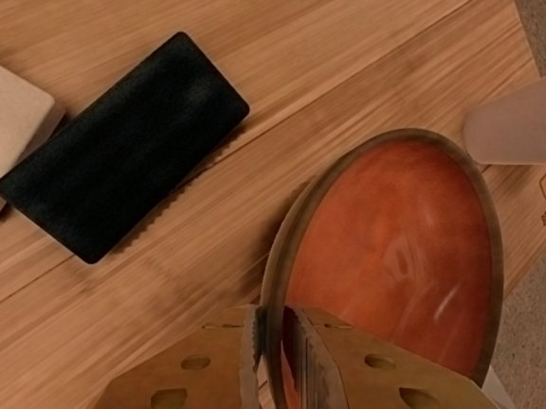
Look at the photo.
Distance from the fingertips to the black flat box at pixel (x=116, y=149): 12.2 centimetres.
